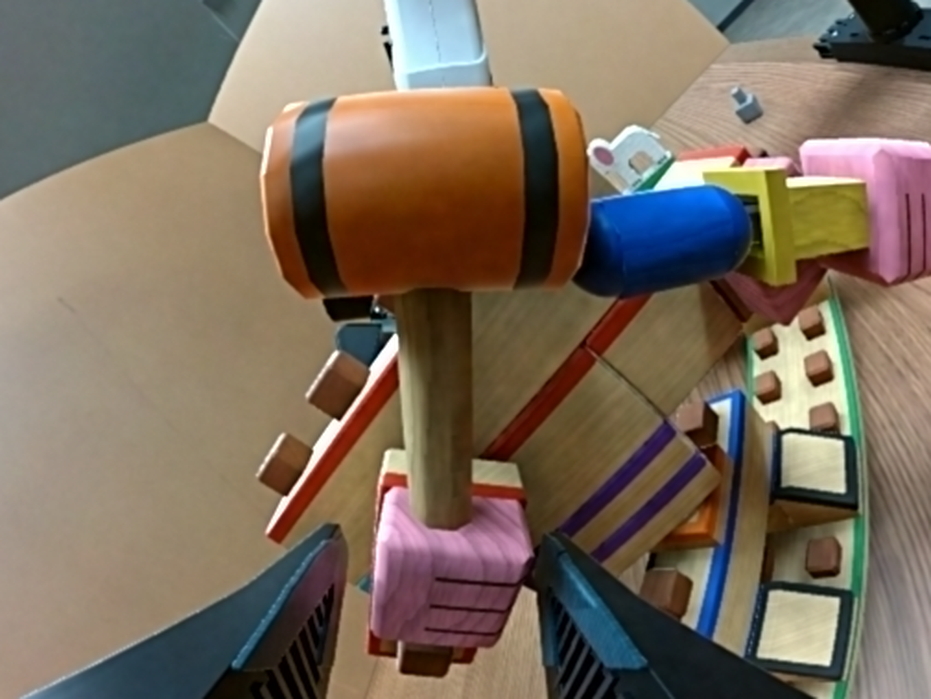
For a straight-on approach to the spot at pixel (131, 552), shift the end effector 289 mm left and 207 mm down.
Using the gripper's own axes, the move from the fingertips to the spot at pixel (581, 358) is 30 mm right, 39 mm up and 18 mm forward.
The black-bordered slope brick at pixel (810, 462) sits 146 mm from the gripper's fingertips.
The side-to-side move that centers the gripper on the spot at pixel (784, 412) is 172 mm right.
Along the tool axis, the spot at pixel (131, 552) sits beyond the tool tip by 163 mm.
